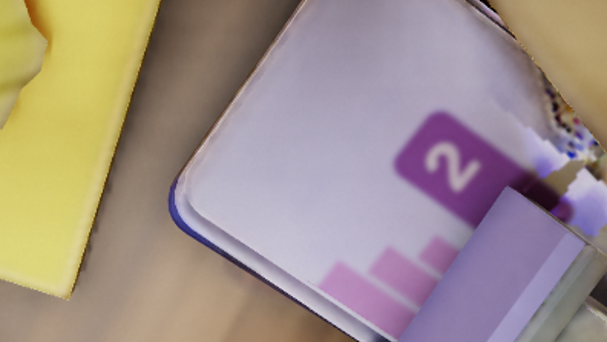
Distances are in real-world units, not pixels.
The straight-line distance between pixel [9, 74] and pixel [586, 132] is 10.8 centimeters.
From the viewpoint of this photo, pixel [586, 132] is 14.8 centimeters away.
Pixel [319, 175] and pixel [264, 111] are 1.6 centimeters apart.
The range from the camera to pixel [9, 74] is 14.0 centimeters.
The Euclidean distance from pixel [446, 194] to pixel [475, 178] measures 0.6 centimeters.
